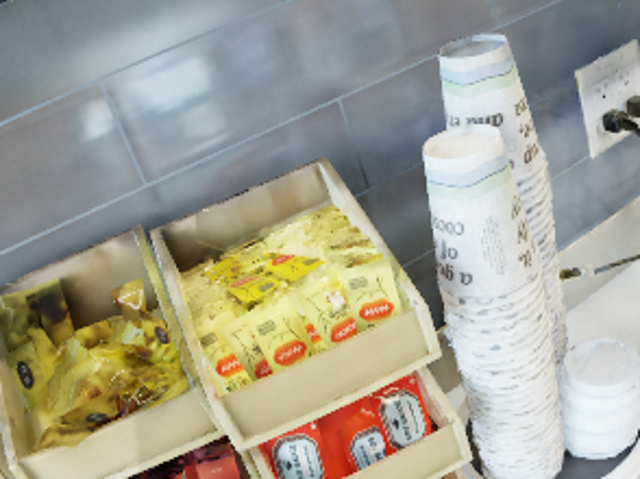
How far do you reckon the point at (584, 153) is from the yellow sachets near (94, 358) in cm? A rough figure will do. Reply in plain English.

I'd say 61 centimetres.

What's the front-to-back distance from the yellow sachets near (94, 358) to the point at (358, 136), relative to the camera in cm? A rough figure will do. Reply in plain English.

14 centimetres more distance.

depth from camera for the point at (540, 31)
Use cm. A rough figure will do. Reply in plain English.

Depth: 66 centimetres.

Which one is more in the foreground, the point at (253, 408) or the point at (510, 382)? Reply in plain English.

Going with the point at (253, 408).

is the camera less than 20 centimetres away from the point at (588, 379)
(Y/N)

N.

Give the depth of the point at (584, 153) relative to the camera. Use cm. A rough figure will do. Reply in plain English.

74 centimetres from the camera.

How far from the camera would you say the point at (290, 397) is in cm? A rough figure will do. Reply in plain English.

44 centimetres from the camera.

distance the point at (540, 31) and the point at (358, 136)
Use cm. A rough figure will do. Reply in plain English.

~25 centimetres

